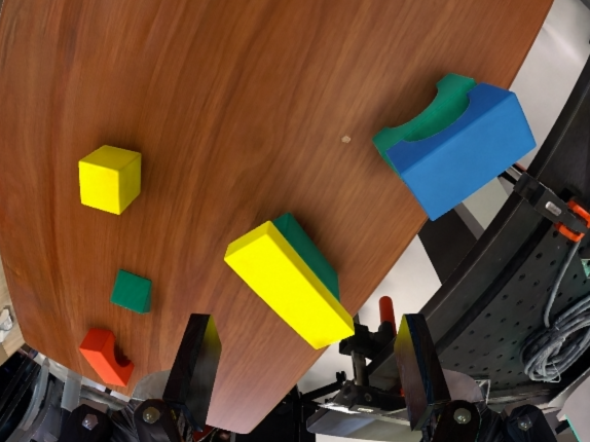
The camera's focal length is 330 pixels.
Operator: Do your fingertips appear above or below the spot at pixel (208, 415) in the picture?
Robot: above
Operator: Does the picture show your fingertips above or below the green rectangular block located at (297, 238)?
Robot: below
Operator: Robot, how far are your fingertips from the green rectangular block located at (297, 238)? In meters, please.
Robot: 0.07 m
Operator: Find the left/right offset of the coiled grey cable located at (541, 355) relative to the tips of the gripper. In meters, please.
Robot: 0.25 m right
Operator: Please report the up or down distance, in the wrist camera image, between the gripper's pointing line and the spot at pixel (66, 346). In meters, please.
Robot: 0.19 m down
